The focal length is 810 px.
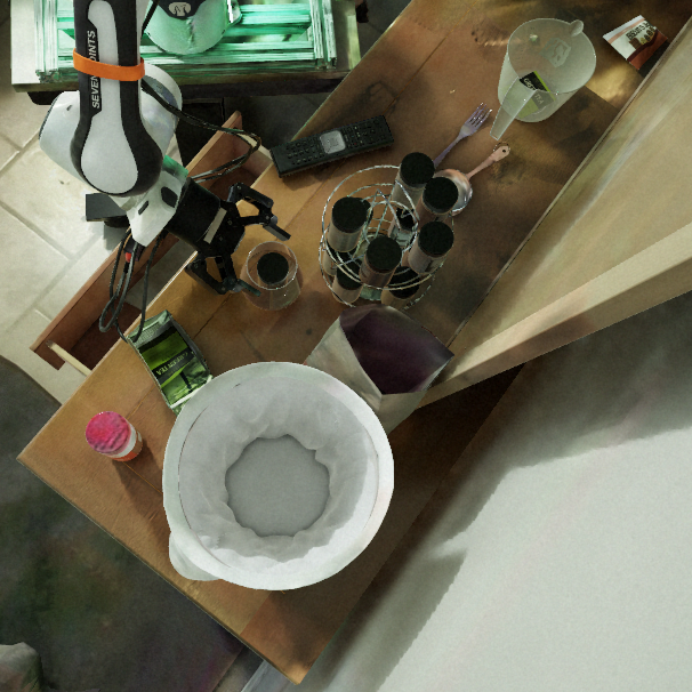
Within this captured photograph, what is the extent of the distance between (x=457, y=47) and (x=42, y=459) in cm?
92.2

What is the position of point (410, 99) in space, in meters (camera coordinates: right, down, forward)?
(0.105, -0.402, 1.321)

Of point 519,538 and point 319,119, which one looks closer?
point 519,538

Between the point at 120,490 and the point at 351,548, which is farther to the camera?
the point at 120,490

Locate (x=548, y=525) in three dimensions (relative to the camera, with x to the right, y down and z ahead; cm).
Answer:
(18.0, 16.0, 73.0)

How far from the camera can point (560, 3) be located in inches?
54.56

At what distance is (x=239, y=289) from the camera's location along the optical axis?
1.103 meters

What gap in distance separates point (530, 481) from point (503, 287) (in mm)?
319

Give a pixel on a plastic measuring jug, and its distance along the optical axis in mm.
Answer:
(554,39), 1275 mm

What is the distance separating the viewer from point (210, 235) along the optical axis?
107.8 centimetres

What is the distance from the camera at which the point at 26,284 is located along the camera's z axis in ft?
6.866

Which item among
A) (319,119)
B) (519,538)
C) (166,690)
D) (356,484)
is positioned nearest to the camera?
(519,538)

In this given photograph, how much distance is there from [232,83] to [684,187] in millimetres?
1042

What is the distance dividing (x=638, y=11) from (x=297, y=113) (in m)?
1.082

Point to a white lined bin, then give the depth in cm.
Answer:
(256, 513), 114.8 cm

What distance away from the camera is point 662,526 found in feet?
1.702

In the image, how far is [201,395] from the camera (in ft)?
2.821

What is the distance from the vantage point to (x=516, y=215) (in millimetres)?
1295

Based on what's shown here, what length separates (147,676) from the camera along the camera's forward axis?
1918mm
